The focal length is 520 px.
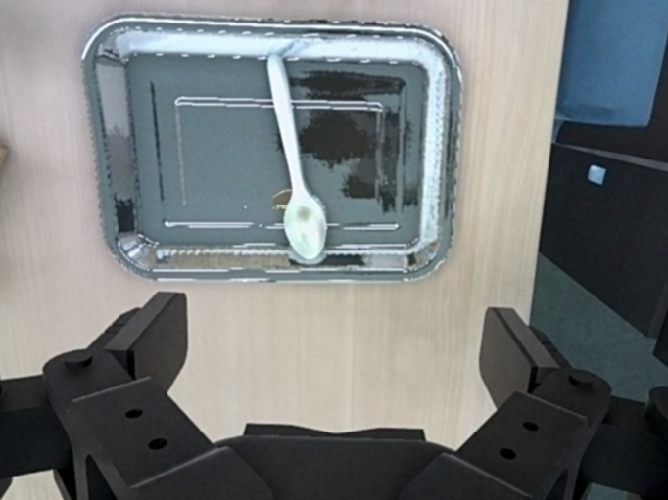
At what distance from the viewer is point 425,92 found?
37.0 centimetres

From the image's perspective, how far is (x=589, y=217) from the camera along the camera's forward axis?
550 mm

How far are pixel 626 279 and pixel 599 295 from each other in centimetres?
4.5

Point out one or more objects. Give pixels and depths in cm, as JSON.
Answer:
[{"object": "white spoon", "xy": [312, 224], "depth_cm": 39.7}]

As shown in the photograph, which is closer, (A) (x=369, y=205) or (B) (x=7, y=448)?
(B) (x=7, y=448)

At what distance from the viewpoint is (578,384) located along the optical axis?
0.102 meters

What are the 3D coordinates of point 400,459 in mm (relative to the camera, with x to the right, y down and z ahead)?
(11, 33, 82)

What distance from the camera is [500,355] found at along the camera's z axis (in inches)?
5.26

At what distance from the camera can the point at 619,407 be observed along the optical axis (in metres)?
0.105

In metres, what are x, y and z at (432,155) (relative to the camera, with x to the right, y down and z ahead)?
(0.073, -0.070, 0.376)

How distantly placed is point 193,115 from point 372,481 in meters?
0.343

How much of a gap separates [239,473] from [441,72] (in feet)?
1.109

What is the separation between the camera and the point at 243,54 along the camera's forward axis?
14.24 inches

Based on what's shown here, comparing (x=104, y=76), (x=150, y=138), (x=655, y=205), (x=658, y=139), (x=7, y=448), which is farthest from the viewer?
(x=658, y=139)

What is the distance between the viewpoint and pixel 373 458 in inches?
3.23

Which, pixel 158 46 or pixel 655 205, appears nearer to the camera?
pixel 158 46

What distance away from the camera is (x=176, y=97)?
1.227 ft

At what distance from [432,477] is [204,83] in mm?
354
